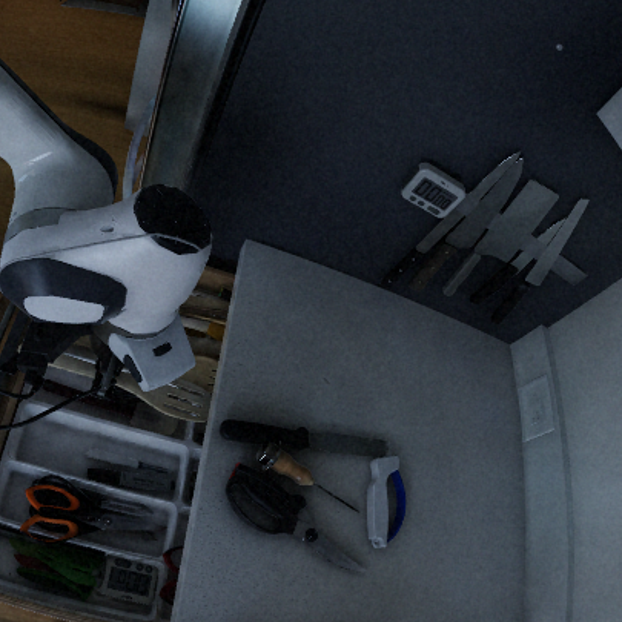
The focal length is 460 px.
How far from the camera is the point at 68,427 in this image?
2.062 feet

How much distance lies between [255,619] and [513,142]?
0.728 metres

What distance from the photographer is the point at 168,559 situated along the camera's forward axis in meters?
0.546

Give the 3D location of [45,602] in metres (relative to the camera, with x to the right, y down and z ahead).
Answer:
(-0.350, 0.388, 0.448)

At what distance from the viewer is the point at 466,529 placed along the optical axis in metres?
0.684

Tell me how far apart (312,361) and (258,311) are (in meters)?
0.116

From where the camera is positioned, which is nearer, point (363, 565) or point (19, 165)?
point (19, 165)

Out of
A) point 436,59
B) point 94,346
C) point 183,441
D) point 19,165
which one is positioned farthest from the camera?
point 183,441

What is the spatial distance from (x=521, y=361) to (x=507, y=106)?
0.569m

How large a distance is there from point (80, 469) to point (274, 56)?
0.653m

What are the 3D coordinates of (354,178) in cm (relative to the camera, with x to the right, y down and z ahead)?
(6.9, -20.2, 68.3)

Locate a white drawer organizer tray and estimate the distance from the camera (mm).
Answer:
[56,443], 608 mm

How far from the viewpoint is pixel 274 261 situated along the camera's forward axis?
78.9cm

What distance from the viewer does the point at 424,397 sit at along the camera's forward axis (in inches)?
30.82

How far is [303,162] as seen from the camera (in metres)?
0.665

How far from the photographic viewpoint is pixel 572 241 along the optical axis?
0.717m

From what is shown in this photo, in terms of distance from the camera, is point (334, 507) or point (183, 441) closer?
point (334, 507)

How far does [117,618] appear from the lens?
48.1cm
